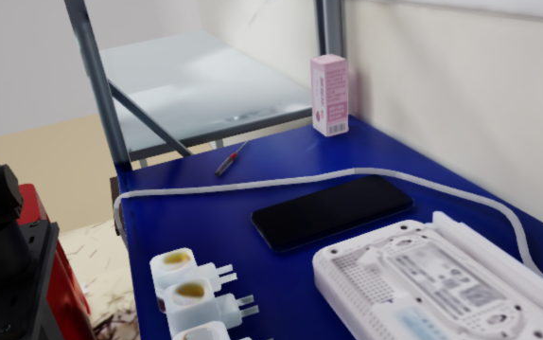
Input: Which object lies further away from the lens, the white cable at [511, 218] or the pink box at [324, 102]?
Output: The pink box
Input: how far away is the white cable at [511, 218] from pixel [340, 91]
Output: 32.9 cm
Input: what depth is pixel [23, 241] at
Output: 45.5 cm
Input: From this vantage point, how far off is the black smartphone at [322, 214]?
Output: 51.7 cm
Input: Pixel [51, 313] is how far from the camera?
Output: 51.9 cm
